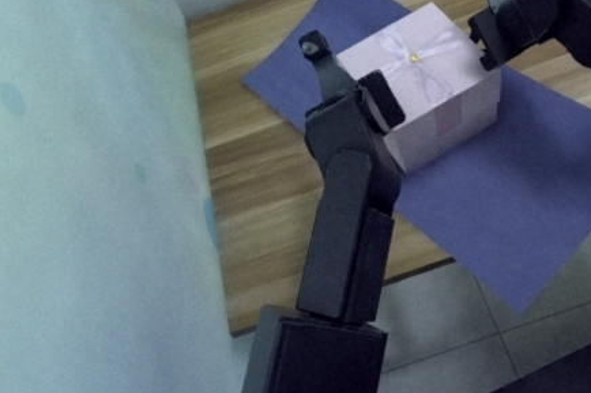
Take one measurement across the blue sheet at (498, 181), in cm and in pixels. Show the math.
Physical size ≈ 26.3 cm
Edge pixels: (442, 249), (569, 97)
Size in the image = sqrt((569 - 442)^2 + (249 - 97)^2) = 198 px
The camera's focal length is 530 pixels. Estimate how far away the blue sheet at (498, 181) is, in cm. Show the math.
Distance from the camera = focal length * physical size / size in the image = 530 * 26.3 / 198 = 70.4 cm
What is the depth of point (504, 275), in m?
0.65
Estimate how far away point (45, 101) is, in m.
0.45
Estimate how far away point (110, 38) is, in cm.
62.5
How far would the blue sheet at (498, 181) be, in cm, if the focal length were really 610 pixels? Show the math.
Distance from the camera = focal length * physical size / size in the image = 610 * 26.3 / 198 = 81.0 cm
